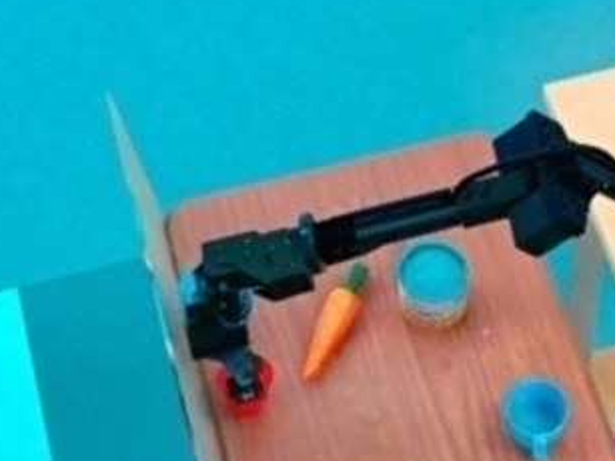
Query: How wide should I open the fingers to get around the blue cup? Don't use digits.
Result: six centimetres
